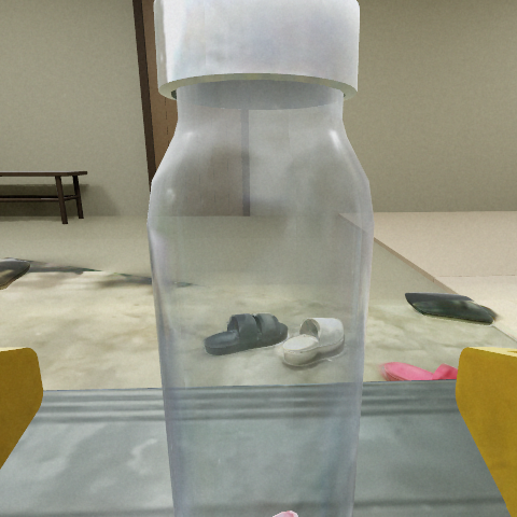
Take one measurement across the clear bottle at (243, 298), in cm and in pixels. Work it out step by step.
Physical size ≈ 3.9 cm
Opposite edges: (153, 298), (369, 298)
Apparent size = 369 - 153 = 216 px
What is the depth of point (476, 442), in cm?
7.4
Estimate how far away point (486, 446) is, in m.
0.07
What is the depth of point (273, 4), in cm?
4.9
